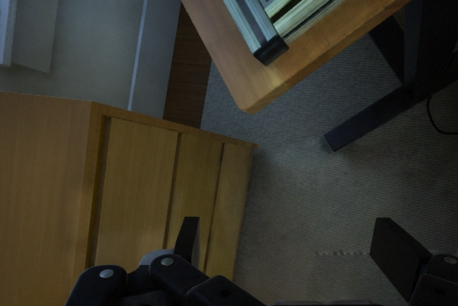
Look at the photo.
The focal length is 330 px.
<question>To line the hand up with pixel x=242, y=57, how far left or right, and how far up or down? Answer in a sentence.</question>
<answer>The lateral and vertical move bringing the gripper in line with pixel x=242, y=57 is 0 in to the left and 4 in up.</answer>
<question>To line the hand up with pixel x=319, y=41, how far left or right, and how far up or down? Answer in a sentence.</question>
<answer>The lateral and vertical move bringing the gripper in line with pixel x=319, y=41 is 3 in to the right and 4 in up.</answer>
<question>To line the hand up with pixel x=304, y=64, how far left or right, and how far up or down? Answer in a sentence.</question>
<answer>The lateral and vertical move bringing the gripper in line with pixel x=304, y=64 is 3 in to the right and 3 in up.</answer>
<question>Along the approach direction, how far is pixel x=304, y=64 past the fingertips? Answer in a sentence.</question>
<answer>Moving straight along its axis, the tool tip reaches the level of pixel x=304, y=64 after 11 in.</answer>
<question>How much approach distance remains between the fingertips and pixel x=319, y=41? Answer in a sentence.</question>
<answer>In the pointing direction, the distance still to close between the jaws and pixel x=319, y=41 is 11 in.</answer>
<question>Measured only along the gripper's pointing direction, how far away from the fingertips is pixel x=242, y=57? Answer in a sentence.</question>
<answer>The fingertips would draw level with pixel x=242, y=57 after a forward move of 13 in.</answer>
